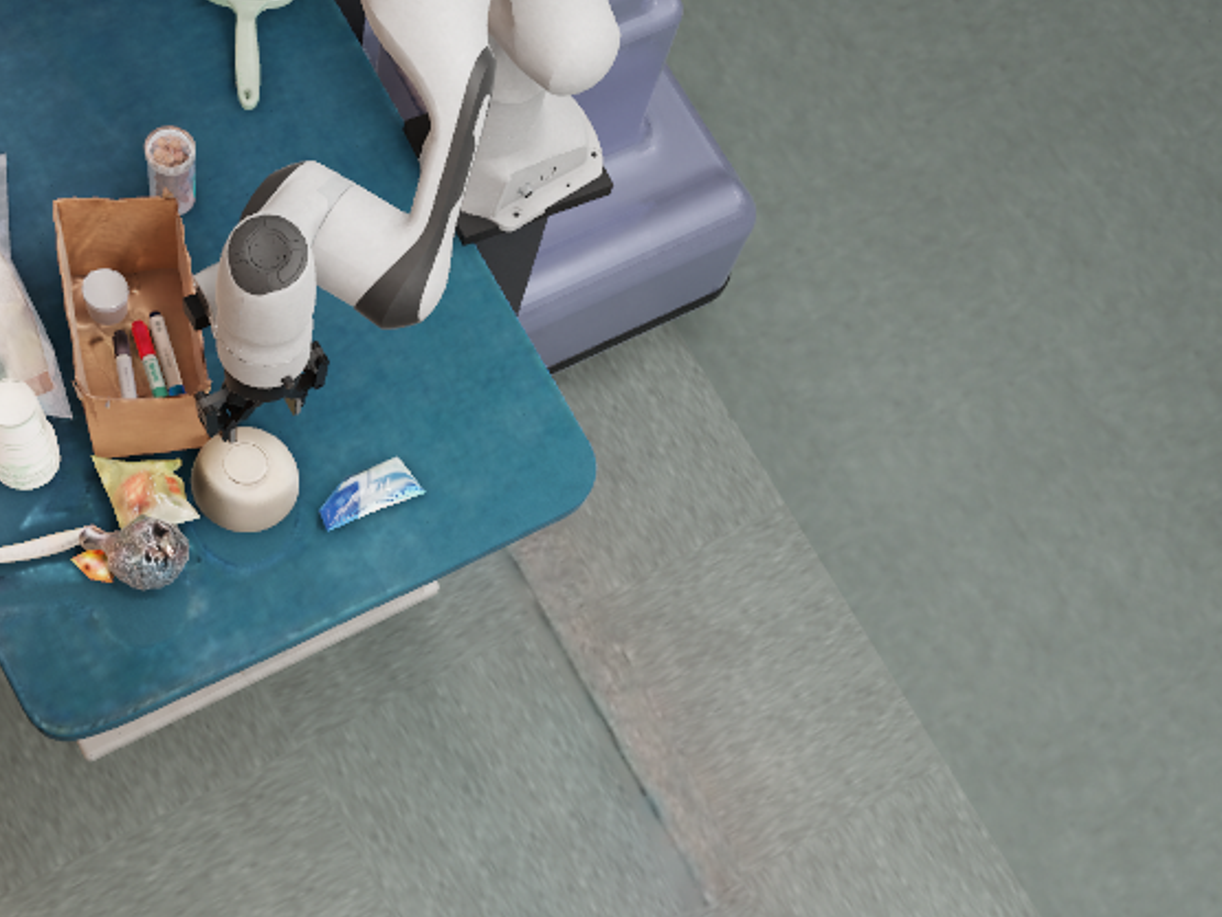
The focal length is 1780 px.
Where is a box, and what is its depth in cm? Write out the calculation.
Pixel: (157, 282)
Edge pixels: (119, 200), (150, 452)
Size in the image = √((150 - 119)² + (452 - 200)²) = 254 px
Physical size ≈ 27.1 cm
Distance = focal length × physical size / size in the image = 1780 × 27.1 / 254 = 189.9 cm
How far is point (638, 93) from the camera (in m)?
2.472
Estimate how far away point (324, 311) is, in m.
2.076
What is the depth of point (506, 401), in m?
2.078
